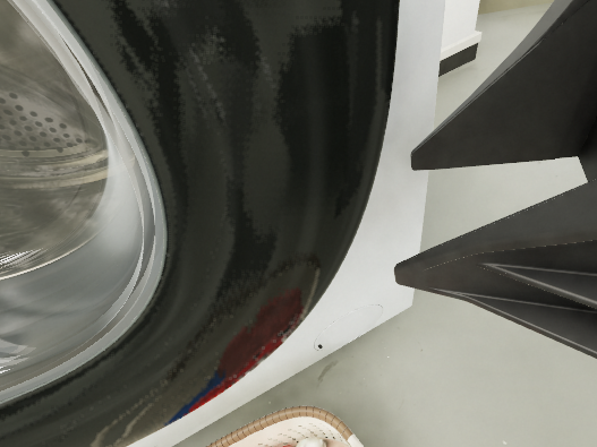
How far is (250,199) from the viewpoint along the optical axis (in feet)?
0.424

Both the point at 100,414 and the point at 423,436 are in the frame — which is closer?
the point at 100,414

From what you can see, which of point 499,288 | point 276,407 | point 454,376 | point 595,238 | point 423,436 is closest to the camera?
point 595,238

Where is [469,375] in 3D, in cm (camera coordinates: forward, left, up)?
(36.7, -25.0, -22.2)

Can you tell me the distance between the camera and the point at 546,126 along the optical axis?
4.82 inches

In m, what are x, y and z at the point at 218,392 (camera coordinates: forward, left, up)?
(0.226, 0.062, -0.137)

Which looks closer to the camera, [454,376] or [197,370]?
[197,370]

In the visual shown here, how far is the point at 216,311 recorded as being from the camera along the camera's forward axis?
0.575ft

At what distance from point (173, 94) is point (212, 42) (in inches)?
0.85

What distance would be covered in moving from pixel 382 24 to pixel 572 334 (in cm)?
11.5

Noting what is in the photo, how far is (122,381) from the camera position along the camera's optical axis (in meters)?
0.197

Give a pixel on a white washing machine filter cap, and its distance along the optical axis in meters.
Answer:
(351, 329), 0.384 meters

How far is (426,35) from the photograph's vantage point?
14.8 centimetres

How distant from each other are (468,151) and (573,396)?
41.8 centimetres

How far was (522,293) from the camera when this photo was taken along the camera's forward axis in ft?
0.289

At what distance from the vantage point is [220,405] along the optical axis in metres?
0.376

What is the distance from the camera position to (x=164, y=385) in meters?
0.205

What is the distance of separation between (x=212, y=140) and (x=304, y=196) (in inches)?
1.67
